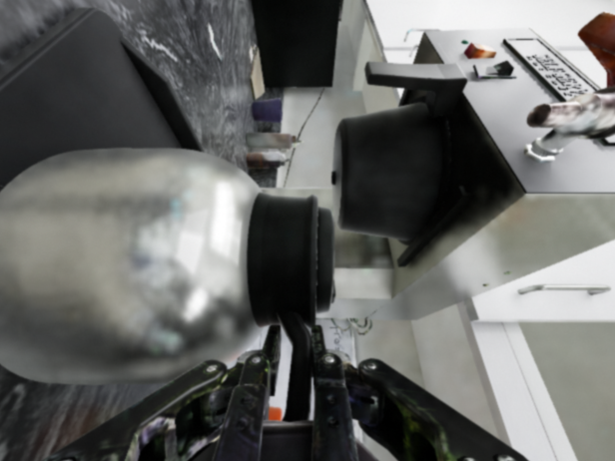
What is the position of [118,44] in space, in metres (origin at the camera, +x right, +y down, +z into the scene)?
(-0.197, -0.193, 0.234)

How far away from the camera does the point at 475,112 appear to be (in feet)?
0.55

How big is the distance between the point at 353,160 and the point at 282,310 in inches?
5.83

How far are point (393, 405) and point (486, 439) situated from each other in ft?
0.12

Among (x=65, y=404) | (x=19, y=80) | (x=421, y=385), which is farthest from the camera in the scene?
(x=421, y=385)

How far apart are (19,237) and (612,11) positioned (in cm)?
168.3

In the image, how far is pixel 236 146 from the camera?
2.271 ft

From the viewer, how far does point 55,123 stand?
0.17m

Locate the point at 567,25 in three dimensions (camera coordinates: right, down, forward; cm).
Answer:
(89.2, -70.3, 80.5)

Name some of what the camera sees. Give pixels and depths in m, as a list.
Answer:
- purple tumbler [263,111]: 0.894 m
- black tapered container [388,167]: 0.205 m
- flat beige box [256,90]: 0.931 m
- silver coffee pot [86,287]: 0.094 m
- greyish squeeze bottle [290,140]: 0.805 m

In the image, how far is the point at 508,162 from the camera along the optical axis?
0.467 ft

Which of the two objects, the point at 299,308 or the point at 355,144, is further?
the point at 355,144

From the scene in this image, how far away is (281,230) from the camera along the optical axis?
0.13m

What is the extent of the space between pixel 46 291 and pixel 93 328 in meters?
0.03

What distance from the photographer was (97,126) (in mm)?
209

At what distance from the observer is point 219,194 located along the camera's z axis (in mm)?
125

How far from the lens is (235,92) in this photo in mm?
683

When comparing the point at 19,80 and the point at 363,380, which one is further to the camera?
the point at 19,80
